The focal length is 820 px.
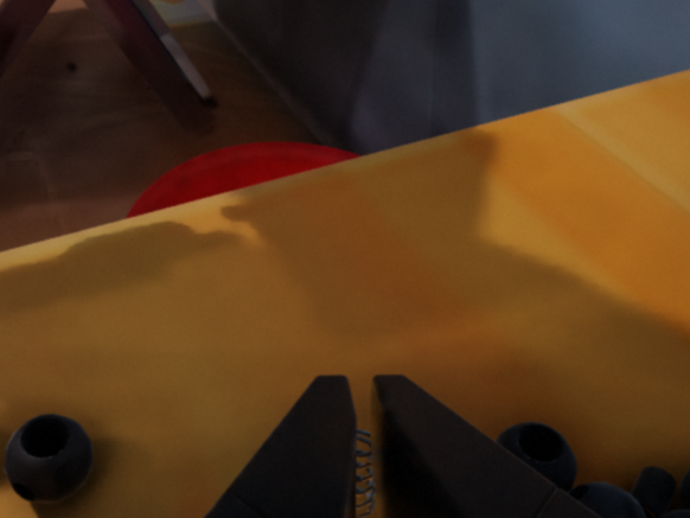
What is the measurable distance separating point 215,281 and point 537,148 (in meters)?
0.131

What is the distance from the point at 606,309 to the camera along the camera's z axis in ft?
0.782

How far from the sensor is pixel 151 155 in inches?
41.83

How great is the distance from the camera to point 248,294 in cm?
22.4

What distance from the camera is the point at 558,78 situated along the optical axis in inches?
28.60

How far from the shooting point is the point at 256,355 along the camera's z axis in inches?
8.25

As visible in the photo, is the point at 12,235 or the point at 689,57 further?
the point at 12,235

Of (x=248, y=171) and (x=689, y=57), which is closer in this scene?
(x=689, y=57)

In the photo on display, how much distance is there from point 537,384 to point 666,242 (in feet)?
0.260

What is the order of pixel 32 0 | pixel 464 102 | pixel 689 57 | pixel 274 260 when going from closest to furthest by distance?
pixel 274 260 → pixel 689 57 → pixel 464 102 → pixel 32 0

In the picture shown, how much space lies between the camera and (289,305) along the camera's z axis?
223 millimetres

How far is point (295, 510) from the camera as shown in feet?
0.231

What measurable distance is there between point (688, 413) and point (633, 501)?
51 millimetres

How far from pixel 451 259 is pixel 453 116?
2.109ft

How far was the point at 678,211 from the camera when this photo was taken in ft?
0.906

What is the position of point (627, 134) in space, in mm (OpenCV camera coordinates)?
(102, -46, 307)

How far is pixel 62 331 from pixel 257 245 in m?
0.061

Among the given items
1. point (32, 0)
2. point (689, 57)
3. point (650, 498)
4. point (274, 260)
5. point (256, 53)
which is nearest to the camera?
point (650, 498)

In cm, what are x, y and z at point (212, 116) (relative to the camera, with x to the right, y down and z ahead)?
(-18.0, -19.3, 109.8)

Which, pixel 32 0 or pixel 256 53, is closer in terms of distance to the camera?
pixel 32 0

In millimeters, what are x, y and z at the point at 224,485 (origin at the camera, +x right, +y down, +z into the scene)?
(-27, 49, 182)

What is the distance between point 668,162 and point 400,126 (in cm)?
67.0

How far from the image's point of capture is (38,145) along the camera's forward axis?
3.445 feet
